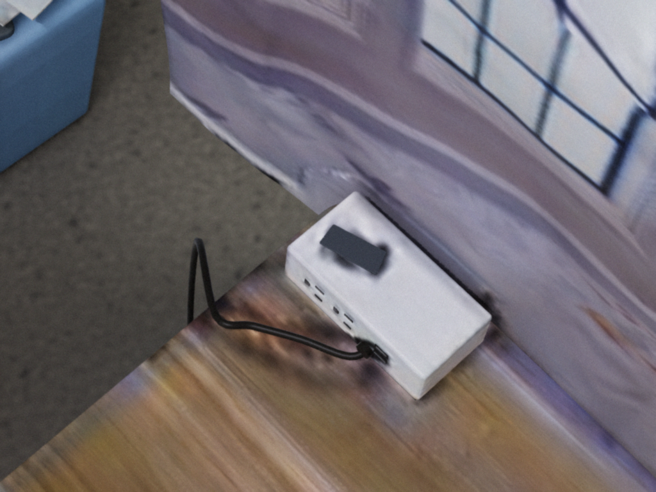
<question>What's the range from the camera to the white power outlet box @ <420, 305>? Round it.</question>
<answer>116 centimetres</answer>
<question>Guess how far the surface at <408, 236> is from the lens. Round it.</question>
<answer>122 centimetres</answer>
<question>Please determine whether the surface at <58, 158> is closer to the camera than the surface at <298, 24>. Write 1 for yes and 0 for no.</question>
<answer>0</answer>
<question>Give me the depth of the surface at <141, 395>. Round it.</question>
<answer>117 centimetres</answer>
<question>Distance of the surface at <521, 364> relative to the white power outlet box @ <420, 305>? Round it.</question>
<answer>9 centimetres</answer>
<question>Which of the surface at <203, 184> or the surface at <254, 108> is the shorter distance from the camera?</question>
<answer>the surface at <254, 108></answer>
<question>How far off is the surface at <58, 158> from the surface at <254, 108>? Round it.</question>
<answer>106 centimetres</answer>
